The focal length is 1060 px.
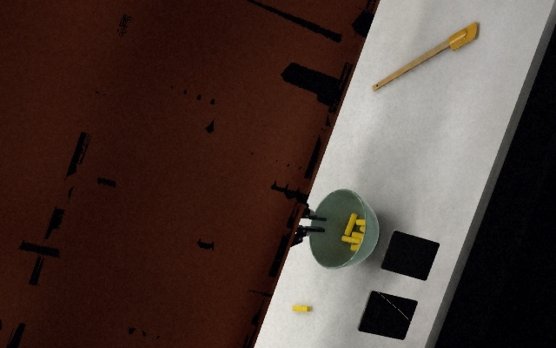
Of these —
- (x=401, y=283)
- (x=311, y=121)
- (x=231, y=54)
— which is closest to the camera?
(x=231, y=54)

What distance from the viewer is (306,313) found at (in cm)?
232.0

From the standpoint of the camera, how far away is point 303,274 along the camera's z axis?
235.5cm

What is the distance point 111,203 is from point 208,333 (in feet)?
0.93

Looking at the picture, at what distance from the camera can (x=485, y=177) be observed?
2028 millimetres

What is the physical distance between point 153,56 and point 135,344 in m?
0.42

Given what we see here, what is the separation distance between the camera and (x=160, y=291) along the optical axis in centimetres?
153.8

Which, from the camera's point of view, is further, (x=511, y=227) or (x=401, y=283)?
(x=401, y=283)

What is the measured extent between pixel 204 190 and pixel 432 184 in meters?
0.72

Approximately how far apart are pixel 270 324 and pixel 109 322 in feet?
3.07

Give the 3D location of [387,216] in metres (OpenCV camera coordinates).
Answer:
(0.227, 0.087, 2.200)

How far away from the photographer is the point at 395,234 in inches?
69.73

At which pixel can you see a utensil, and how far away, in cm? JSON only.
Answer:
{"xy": [464, 38], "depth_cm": 214.3}

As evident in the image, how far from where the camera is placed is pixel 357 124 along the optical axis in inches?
91.87

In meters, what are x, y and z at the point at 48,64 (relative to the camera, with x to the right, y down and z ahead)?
(-0.291, -0.138, 1.346)

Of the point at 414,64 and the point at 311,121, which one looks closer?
the point at 311,121

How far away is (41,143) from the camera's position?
1369mm

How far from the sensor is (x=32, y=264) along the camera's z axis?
1.41 meters
